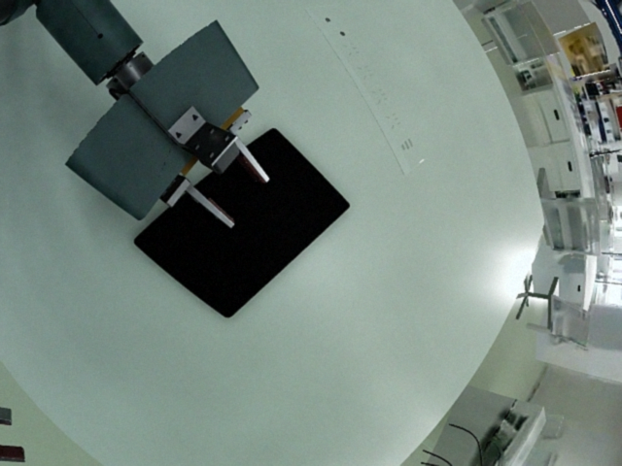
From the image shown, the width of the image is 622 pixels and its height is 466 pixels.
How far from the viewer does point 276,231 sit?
286 millimetres

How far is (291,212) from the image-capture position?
292 mm

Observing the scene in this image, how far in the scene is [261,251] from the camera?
27.9cm

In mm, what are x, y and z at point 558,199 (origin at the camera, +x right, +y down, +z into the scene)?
(1645, -223, 1243)

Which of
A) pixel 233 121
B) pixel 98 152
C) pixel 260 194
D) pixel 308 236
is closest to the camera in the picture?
pixel 98 152

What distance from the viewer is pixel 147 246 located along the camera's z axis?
9.01 inches

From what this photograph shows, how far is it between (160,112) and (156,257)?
5.60 inches

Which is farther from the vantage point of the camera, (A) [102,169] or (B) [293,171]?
(B) [293,171]

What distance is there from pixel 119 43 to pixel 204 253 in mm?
203

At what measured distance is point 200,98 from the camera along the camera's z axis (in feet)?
0.564

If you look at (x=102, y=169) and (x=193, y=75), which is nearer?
(x=102, y=169)

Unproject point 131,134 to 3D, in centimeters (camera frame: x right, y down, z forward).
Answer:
(-12.0, -6.6, 14.4)

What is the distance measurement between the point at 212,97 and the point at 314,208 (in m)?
0.167

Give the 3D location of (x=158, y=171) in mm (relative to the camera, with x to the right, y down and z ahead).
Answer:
(-110, -45, 169)

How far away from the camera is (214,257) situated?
0.258 m

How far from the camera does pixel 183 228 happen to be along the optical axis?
0.801 ft

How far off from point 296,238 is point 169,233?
13.6cm

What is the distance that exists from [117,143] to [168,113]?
4.2cm

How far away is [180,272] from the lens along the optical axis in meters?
0.244

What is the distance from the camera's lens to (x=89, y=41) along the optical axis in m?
0.096

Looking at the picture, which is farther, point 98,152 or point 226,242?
point 226,242

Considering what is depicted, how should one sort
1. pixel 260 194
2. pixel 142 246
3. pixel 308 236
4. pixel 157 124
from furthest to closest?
pixel 308 236
pixel 260 194
pixel 142 246
pixel 157 124

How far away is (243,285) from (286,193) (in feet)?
0.357
